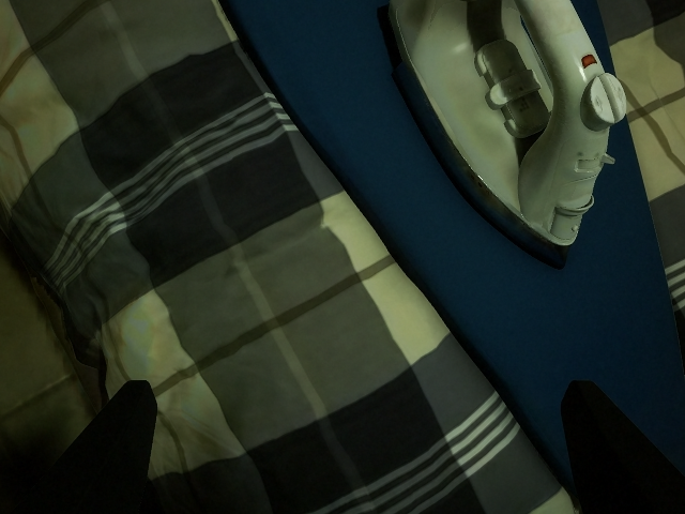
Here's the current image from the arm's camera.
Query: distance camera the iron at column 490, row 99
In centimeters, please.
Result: The range from the camera to the iron at column 490, row 99 is 41.4 cm.
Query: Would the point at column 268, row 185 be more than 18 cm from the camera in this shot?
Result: Yes
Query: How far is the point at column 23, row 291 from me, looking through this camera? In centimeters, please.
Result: The point at column 23, row 291 sits 102.2 cm from the camera.
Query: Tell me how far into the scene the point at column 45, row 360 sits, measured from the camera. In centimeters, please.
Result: Relative to the camera, the point at column 45, row 360 sits at a depth of 101.0 cm.
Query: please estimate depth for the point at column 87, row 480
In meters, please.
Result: Along the camera's viewing axis, the point at column 87, row 480 is 0.092 m out.
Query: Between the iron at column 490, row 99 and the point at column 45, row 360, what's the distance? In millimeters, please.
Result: The vector from the iron at column 490, row 99 to the point at column 45, row 360 has a length of 932 mm.
